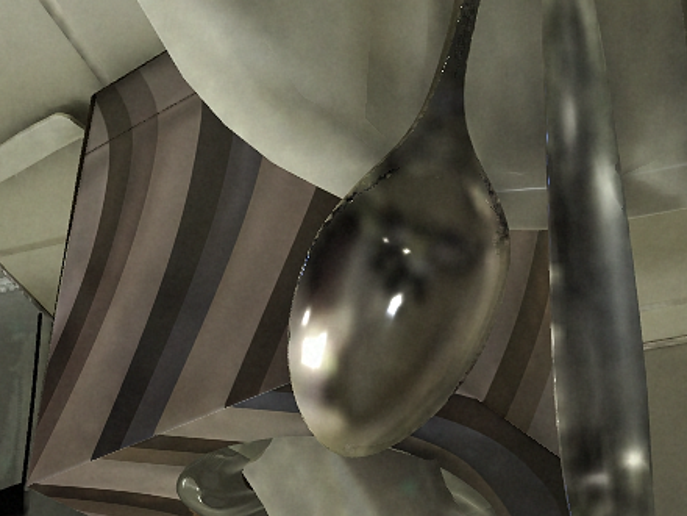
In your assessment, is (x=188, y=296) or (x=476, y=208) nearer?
(x=476, y=208)

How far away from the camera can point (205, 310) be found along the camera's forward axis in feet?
0.88

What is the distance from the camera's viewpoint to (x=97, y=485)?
10.93 inches

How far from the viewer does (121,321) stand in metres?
0.29

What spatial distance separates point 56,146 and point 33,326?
0.12 m

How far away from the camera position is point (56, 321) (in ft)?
1.01

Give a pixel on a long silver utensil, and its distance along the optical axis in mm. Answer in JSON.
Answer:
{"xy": [608, 499], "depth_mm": 215}

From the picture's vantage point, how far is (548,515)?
0.29 meters

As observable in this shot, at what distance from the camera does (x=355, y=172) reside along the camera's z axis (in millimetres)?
210

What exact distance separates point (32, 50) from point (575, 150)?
0.630ft

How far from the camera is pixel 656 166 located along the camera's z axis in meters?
0.21

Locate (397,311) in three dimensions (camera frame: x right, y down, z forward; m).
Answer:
(0.009, 0.009, 0.205)

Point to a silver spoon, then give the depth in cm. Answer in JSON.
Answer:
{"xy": [411, 344], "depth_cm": 20.8}

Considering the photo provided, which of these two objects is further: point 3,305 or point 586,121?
point 3,305

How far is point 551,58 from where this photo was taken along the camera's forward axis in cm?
21.1

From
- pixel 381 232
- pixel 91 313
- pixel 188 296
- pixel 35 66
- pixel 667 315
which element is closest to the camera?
pixel 381 232

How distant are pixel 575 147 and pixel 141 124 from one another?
155mm

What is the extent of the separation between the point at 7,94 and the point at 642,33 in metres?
0.21

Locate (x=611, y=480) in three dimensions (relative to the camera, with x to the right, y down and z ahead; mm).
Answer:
(49, 41, 216)
